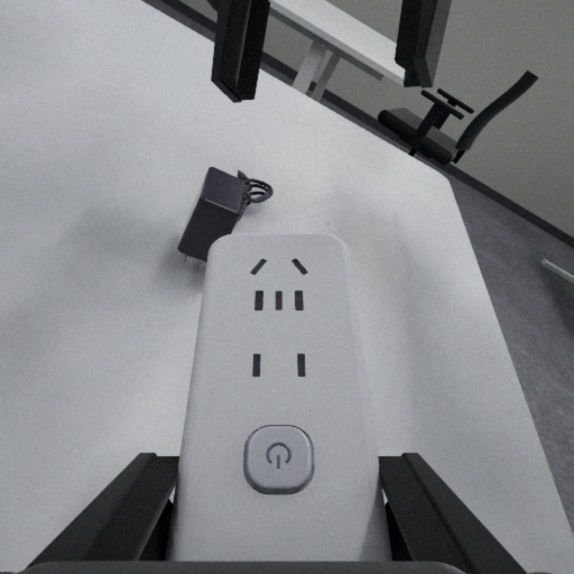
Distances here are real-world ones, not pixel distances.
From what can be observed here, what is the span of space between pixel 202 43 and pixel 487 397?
766mm

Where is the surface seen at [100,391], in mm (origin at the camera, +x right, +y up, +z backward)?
(-96, -54, -244)

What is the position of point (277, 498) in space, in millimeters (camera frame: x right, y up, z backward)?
(-2, -50, -112)

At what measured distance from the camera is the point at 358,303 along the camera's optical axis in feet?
1.406

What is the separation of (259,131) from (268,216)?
0.735 feet

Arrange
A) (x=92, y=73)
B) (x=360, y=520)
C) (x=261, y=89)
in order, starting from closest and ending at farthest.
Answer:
1. (x=360, y=520)
2. (x=92, y=73)
3. (x=261, y=89)

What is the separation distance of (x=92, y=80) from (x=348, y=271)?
484 millimetres

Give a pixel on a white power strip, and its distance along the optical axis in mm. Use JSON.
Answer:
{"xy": [248, 434], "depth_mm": 122}

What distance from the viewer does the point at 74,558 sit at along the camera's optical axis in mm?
80

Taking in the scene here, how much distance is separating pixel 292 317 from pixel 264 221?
32.4 centimetres

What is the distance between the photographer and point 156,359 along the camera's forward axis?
277 mm

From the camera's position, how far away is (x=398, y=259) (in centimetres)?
54.2

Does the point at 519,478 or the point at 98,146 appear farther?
the point at 98,146

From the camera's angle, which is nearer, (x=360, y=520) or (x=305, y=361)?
(x=360, y=520)

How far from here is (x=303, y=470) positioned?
115mm

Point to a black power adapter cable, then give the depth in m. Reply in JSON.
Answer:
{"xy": [249, 185], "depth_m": 0.476}

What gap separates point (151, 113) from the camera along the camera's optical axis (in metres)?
0.528

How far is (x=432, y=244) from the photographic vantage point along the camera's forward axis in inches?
24.70

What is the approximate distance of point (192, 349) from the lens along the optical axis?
0.969 ft
